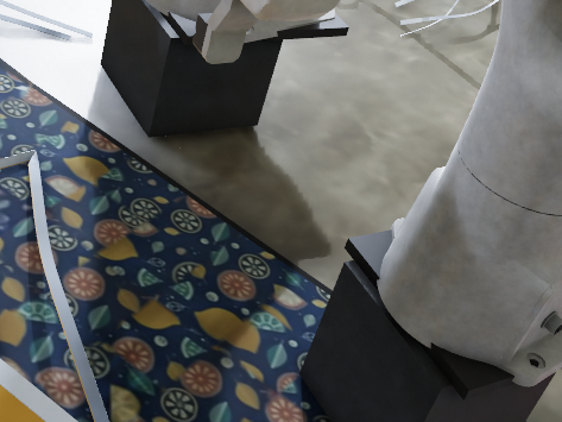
Input: Which of the two, the point at (390, 375) or the point at (524, 70), is further from the camera?
Output: the point at (390, 375)
Input: Please tell me the depth of the white strip at (60, 301) as seen from the camera.
Output: approx. 88.2 cm
Input: How much distance separates the camera from the point at (258, 301)?
Output: approx. 99.6 cm
Input: Depth to the point at (387, 89), please.
Output: approx. 137.4 cm
Input: Find out if the point at (183, 134) is farther than 80 cm from the camera
Output: yep
Input: What's the straight distance from the white strip at (60, 301) over to the point at (387, 89)?
Output: approx. 63.7 cm
Input: What distance is the point at (220, 137) from the camera at?
Output: approx. 118.0 cm
Input: How far from the point at (258, 301) is the point at (183, 134)?
Output: approx. 25.4 cm
